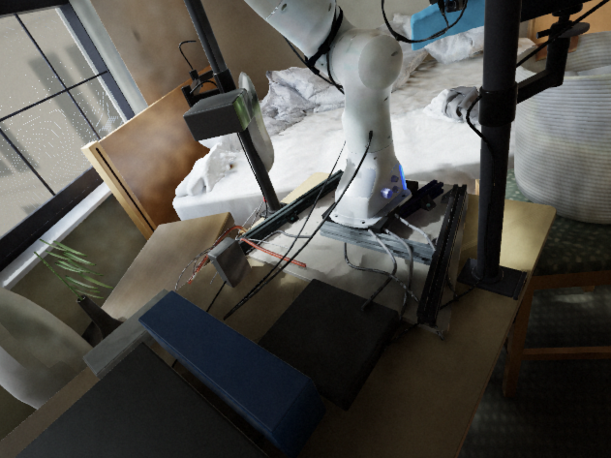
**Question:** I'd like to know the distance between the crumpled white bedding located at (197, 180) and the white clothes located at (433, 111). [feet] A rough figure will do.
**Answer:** around 4 ft

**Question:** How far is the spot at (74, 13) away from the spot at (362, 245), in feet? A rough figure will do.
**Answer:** around 6 ft

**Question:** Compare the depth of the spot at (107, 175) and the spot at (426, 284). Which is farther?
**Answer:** the spot at (107, 175)

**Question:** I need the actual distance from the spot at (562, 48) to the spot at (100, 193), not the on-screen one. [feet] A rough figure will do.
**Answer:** around 5 ft

